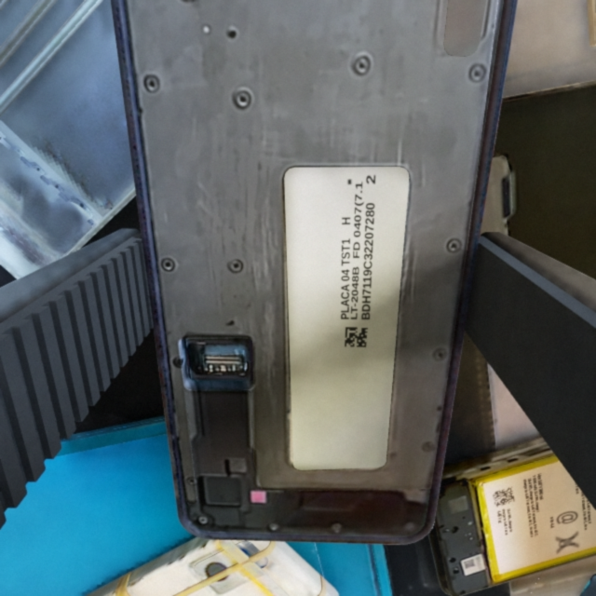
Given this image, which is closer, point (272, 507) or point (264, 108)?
point (264, 108)

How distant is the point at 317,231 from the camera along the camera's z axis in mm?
93

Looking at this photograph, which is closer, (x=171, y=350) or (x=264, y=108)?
(x=264, y=108)

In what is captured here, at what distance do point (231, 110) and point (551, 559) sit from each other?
0.24 m

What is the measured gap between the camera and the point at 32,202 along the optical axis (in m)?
0.15

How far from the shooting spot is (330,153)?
0.285 feet

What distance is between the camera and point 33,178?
0.479 feet

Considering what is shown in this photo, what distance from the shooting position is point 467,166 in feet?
0.29

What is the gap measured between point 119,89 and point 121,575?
20.5cm

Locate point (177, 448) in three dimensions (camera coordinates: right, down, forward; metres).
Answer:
(-0.031, 0.038, 0.115)

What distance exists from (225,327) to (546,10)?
14.3cm

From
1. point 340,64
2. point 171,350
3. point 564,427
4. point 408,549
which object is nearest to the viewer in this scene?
point 564,427

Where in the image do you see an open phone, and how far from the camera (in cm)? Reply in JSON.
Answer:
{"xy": [270, 394], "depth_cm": 10.8}

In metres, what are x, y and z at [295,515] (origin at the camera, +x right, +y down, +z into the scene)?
(-0.001, 0.059, 0.123)

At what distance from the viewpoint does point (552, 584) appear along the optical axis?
0.23 meters

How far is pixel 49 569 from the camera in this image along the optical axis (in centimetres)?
20.2

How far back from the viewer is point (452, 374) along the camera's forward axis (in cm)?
10.4
